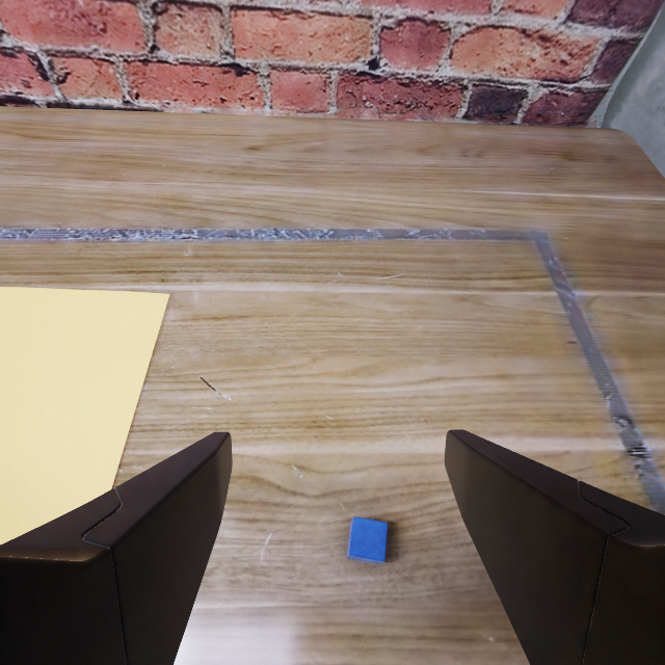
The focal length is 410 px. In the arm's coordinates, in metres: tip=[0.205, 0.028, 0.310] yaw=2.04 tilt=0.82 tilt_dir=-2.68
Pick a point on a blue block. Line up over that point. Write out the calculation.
Blue block: pixel (366, 534)
Going straight down, the gripper lands at: (318, 549)
Offset right in the image ≈ 0.034 m
Offset up in the image ≈ 0.007 m
Image right, in the arm's axes = (cos(yaw), sin(yaw)) = (cos(2.04), sin(2.04)) = (-0.452, 0.892)
Image up, in the arm's axes = (-sin(yaw), cos(yaw)) = (-0.892, -0.452)
Move = offset right × image right + offset up × image up = 0.034 × (-0.452, 0.892) + 0.007 × (-0.892, -0.452) = (-0.022, 0.027) m
Goal = tip + move = (0.205, 0.028) + (-0.022, 0.027) = (0.183, 0.055) m
Distance to move = √((-0.022)² + 0.027²) = 0.035 m
Lined up already (within 0.02 m)? 0.035 ≥ 0.02, so no
